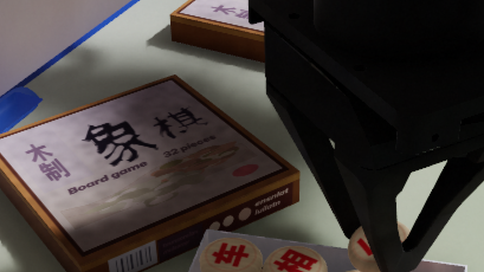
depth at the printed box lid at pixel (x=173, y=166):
41 cm
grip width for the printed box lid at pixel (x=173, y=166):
12 cm
